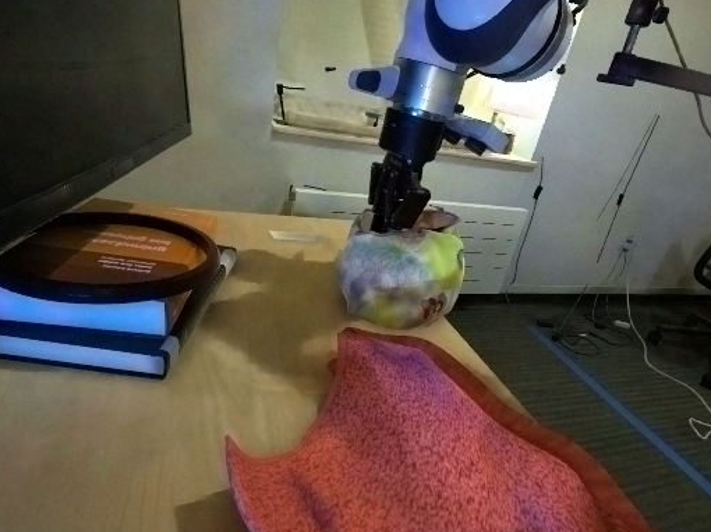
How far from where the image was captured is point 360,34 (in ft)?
6.663

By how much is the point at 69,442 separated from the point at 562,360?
208.4cm

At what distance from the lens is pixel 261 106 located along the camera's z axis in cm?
167.0

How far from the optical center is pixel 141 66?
18.57 inches

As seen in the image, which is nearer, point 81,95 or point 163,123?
point 81,95

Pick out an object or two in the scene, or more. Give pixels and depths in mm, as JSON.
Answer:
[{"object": "black book", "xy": [110, 355], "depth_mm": 399}]

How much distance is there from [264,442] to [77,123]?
0.940 ft

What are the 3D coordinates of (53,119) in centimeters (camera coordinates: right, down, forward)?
(-20.6, -10.0, 31.0)

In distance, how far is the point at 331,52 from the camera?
2.026 metres

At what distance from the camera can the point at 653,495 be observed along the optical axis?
136.5cm

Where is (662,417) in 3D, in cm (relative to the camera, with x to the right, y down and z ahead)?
(124.9, 61.7, 175.6)

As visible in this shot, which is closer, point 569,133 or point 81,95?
point 81,95

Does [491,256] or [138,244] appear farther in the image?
[491,256]

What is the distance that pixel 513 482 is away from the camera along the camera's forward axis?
32.4 cm

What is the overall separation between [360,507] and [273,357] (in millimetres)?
211

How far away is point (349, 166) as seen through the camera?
6.154ft

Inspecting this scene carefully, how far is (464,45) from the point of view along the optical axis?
38.0cm

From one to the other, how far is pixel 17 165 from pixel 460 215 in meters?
1.945
